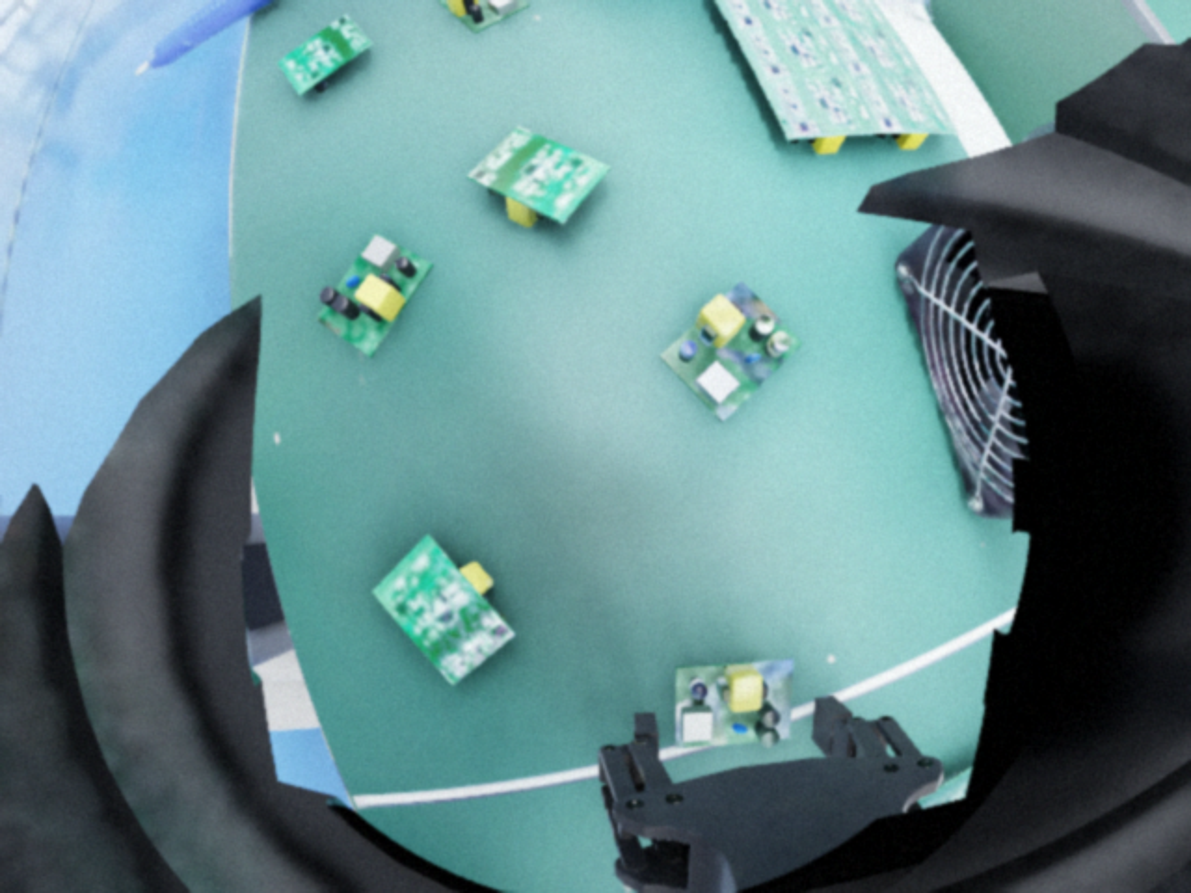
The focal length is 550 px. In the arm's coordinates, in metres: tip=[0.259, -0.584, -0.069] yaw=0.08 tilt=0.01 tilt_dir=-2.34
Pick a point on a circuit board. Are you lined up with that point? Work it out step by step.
Circuit board: at (756, 715)
Where the gripper would land: (729, 714)
Offset right in the picture ~ 0.011 m
Offset up in the picture ~ -0.002 m
Picture right, in the arm's axes = (cos(yaw), sin(yaw)) = (cos(0.08), sin(0.08)) = (0.997, 0.080)
Picture up, in the arm's axes = (-sin(yaw), cos(yaw)) = (-0.080, 0.997)
Move = offset right * picture right + offset up * picture up = 0.011 * (0.997, 0.080) + (-0.002) * (-0.080, 0.997) = (0.011, -0.001) m
Goal = tip + move = (0.259, -0.584) + (0.011, -0.001) = (0.270, -0.585) m
Length of the move = sqrt(0.011**2 + (-0.001)**2) = 0.011 m
Lined up (within 0.02 m)? 0.011 < 0.02, so yes
